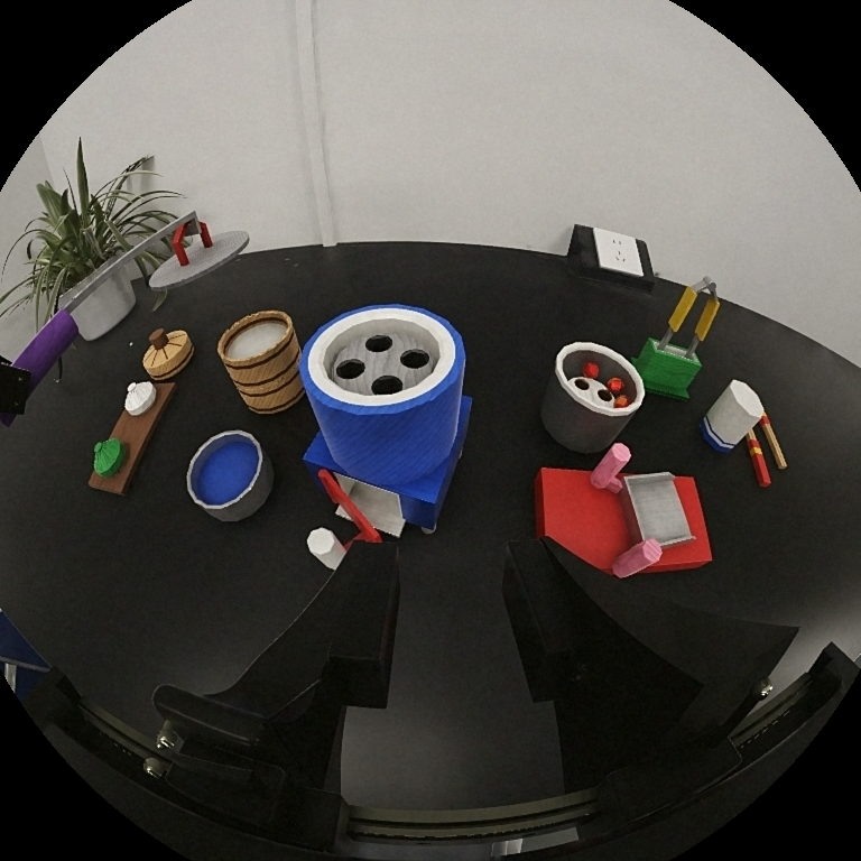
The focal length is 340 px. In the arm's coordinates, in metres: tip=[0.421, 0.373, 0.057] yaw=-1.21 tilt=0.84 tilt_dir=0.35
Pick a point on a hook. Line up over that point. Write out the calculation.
Hook: at (59, 341)
Where the gripper would land: (437, 612)
Gap right in the image ≈ -0.192 m
Gap up in the image ≈ 0.067 m
Image right, in the arm's axes = (cos(yaw), sin(yaw)) = (cos(-1.21), sin(-1.21)) = (0.353, -0.936)
Image up, in the arm's axes = (-sin(yaw), cos(yaw)) = (0.936, 0.353)
Move = gap right · image right + gap up · image up = -0.192 · (0.353, -0.936) + 0.067 · (0.936, 0.353) = (-0.005, 0.203) m
Goal = tip + move = (0.421, 0.373) + (-0.005, 0.203) = (0.416, 0.576) m
Distance to move = √((-0.005)² + 0.203²) = 0.203 m
Lined up to begin with (within 0.02 m)? 0.203 ≥ 0.02, so no
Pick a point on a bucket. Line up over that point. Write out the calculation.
Bucket: at (593, 429)
Where the gripper would land: (437, 612)
Gap right in the image ≈ 0.129 m
Gap up in the image ≈ 0.129 m
Image right, in the arm's axes = (cos(yaw), sin(yaw)) = (cos(-1.21), sin(-1.21)) = (0.353, -0.936)
Image up, in the arm's axes = (-sin(yaw), cos(yaw)) = (0.936, 0.353)
Move = gap right · image right + gap up · image up = 0.129 · (0.353, -0.936) + 0.129 · (0.936, 0.353) = (0.166, -0.075) m
Goal = tip + move = (0.421, 0.373) + (0.166, -0.075) = (0.587, 0.298) m
Distance to move = √(0.166² + (-0.075)²) = 0.182 m
Lined up to begin with (within 0.02 m)? 0.182 ≥ 0.02, so no
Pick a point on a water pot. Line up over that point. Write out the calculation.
Water pot: at (228, 494)
Where the gripper would land: (437, 612)
Gap right in the image ≈ -0.166 m
Gap up in the image ≈ 0.073 m
Image right, in the arm's axes = (cos(yaw), sin(yaw)) = (cos(-1.21), sin(-1.21)) = (0.353, -0.936)
Image up, in the arm's axes = (-sin(yaw), cos(yaw)) = (0.936, 0.353)
Move = gap right · image right + gap up · image up = -0.166 · (0.353, -0.936) + 0.073 · (0.936, 0.353) = (0.010, 0.181) m
Goal = tip + move = (0.421, 0.373) + (0.010, 0.181) = (0.431, 0.554) m
Distance to move = √(0.010² + 0.181²) = 0.181 m
Lined up to begin with (within 0.02 m)? 0.181 ≥ 0.02, so no
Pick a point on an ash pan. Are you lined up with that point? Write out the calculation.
Ash pan: at (648, 510)
Where the gripper would land: (437, 612)
Gap right in the image ≈ 0.167 m
Gap up in the image ≈ 0.059 m
Image right, in the arm's axes = (cos(yaw), sin(yaw)) = (cos(-1.21), sin(-1.21)) = (0.353, -0.936)
Image up, in the arm's axes = (-sin(yaw), cos(yaw)) = (0.936, 0.353)
Move = gap right · image right + gap up · image up = 0.167 · (0.353, -0.936) + 0.059 · (0.936, 0.353) = (0.114, -0.135) m
Goal = tip + move = (0.421, 0.373) + (0.114, -0.135) = (0.535, 0.238) m
Distance to move = √(0.114² + (-0.135)²) = 0.177 m
Lined up (within 0.02 m)? 0.177 ≥ 0.02, so no
